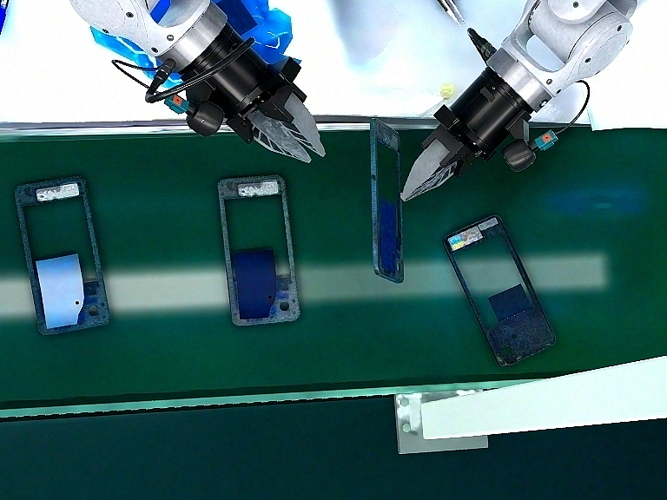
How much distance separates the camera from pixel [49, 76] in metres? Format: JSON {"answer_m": 1.50}
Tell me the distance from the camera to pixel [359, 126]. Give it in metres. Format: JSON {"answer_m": 1.58}
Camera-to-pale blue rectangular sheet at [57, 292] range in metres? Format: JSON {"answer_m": 1.48}
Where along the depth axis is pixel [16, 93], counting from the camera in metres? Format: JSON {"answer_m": 1.49}
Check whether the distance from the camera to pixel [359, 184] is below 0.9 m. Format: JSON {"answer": false}
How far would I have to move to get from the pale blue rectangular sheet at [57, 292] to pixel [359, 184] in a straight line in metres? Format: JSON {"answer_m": 0.36}
